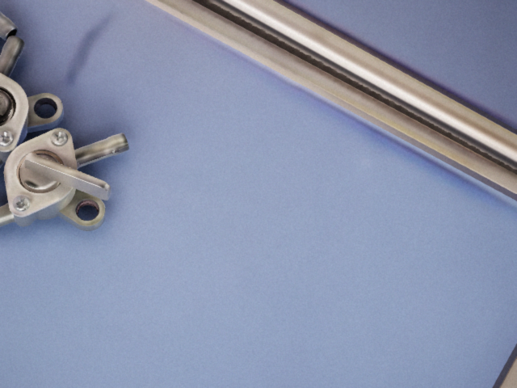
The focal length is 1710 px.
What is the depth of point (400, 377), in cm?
48.7
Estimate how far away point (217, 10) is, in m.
0.540
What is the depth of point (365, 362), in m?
0.488
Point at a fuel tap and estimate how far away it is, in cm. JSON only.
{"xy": [52, 168], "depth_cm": 48.2}
